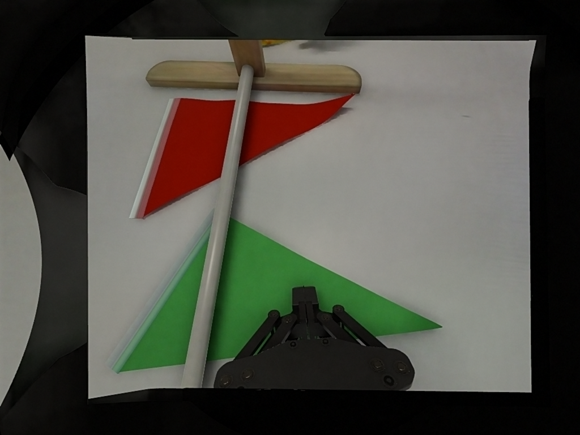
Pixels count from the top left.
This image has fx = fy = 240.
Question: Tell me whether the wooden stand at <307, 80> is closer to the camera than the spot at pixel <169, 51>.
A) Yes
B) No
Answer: A

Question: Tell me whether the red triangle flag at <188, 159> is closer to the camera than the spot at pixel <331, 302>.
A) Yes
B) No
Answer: B

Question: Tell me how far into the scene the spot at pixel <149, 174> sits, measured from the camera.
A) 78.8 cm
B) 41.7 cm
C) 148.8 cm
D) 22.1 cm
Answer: D

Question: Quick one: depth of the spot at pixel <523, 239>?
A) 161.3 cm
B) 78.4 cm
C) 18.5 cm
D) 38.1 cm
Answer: C

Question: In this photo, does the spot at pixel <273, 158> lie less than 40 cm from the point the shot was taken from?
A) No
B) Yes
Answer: B

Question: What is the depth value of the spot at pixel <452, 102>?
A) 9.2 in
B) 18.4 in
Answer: A

